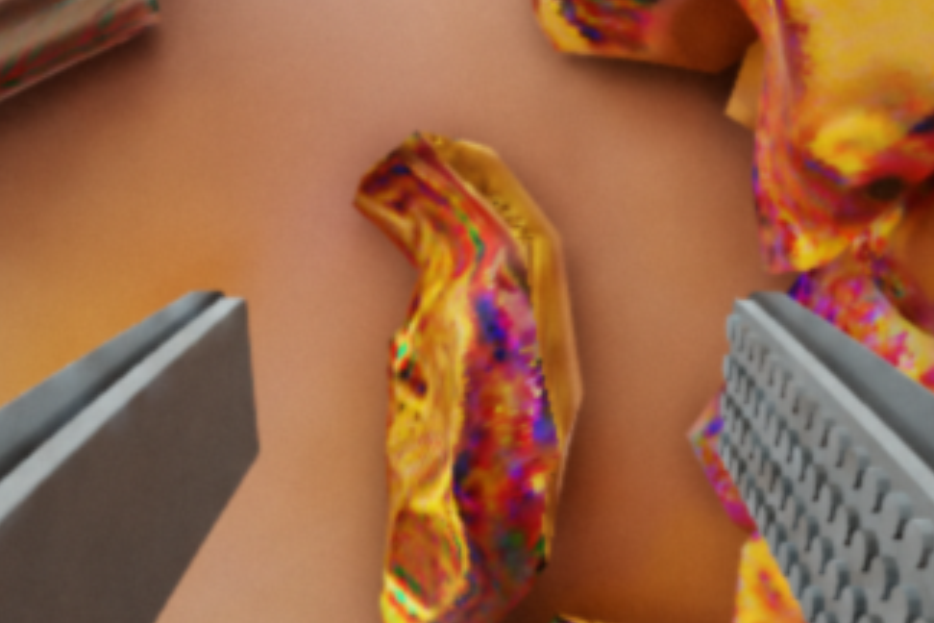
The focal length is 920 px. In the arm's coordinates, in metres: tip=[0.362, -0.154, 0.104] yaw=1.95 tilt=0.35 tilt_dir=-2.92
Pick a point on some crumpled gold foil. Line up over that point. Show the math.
Crumpled gold foil: pixel (477, 485)
Where the gripper would land: (474, 379)
Gap right in the image ≈ 0.001 m
Gap up in the image ≈ -0.020 m
Image right, in the arm's axes = (cos(yaw), sin(yaw)) = (cos(1.95), sin(1.95)) = (-0.370, 0.929)
Image up, in the arm's axes = (-sin(yaw), cos(yaw)) = (-0.929, -0.370)
Move = gap right × image right + gap up × image up = 0.001 × (-0.370, 0.929) + (-0.020) × (-0.929, -0.370) = (0.018, 0.008) m
Target = tip + move = (0.362, -0.154) + (0.018, 0.008) = (0.380, -0.146) m
Distance to move = √(0.018² + 0.008²) = 0.01970 m
Lined up before the move (within 0.02 m)? 0.01970 < 0.02, so yes
